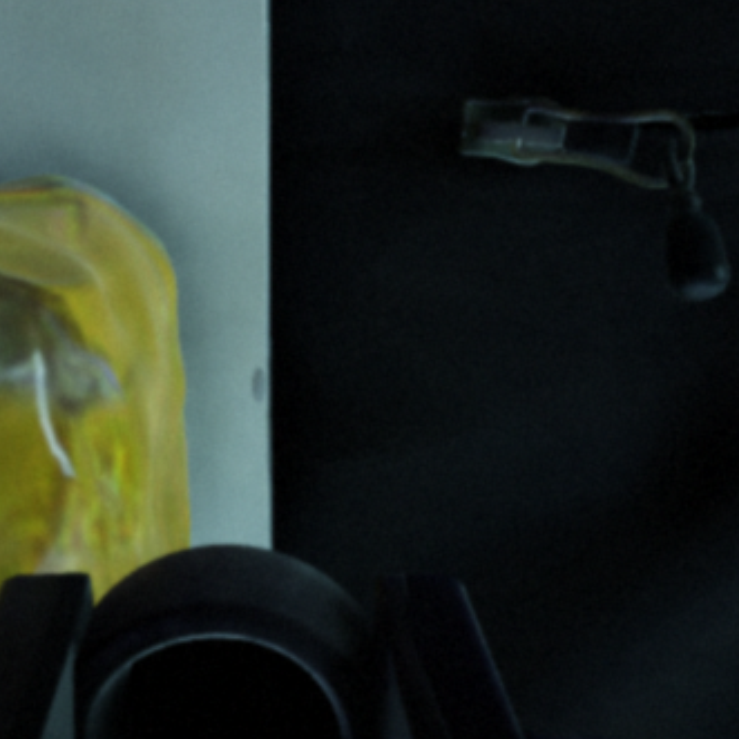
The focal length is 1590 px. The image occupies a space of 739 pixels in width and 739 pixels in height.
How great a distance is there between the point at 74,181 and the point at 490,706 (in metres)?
0.12

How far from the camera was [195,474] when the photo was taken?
0.21 metres

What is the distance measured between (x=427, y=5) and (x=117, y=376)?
0.08 meters

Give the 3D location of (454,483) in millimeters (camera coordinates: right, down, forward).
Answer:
(12, 16, 219)

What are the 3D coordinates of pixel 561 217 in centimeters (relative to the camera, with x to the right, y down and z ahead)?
(2.5, -2.0, 21.5)

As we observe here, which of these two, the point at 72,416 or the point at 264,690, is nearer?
the point at 264,690

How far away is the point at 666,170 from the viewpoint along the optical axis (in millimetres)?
198

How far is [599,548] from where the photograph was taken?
0.724ft

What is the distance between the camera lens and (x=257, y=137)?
202 millimetres

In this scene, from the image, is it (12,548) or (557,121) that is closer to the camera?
(12,548)

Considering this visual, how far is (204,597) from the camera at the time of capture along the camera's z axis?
0.359 feet

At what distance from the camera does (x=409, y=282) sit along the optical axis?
0.710 ft

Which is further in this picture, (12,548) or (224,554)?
(12,548)

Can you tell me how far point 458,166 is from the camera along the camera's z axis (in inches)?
8.40

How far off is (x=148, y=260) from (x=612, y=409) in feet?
0.23

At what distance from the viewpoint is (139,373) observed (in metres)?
0.17

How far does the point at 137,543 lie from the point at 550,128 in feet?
0.26

